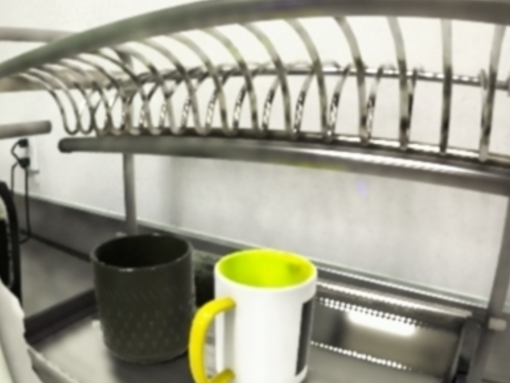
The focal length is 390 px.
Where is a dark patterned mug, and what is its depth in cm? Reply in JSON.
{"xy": [148, 314], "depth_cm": 33.2}
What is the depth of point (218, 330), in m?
0.315
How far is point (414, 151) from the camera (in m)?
0.227
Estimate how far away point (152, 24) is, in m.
0.147
